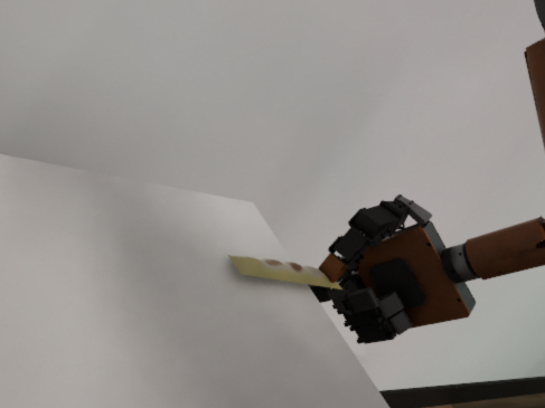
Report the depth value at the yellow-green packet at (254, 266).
Approximately 529 mm.
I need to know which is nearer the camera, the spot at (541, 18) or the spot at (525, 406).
The spot at (541, 18).
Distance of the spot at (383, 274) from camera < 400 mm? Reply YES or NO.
NO
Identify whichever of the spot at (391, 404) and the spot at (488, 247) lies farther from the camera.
The spot at (391, 404), it's more distant.
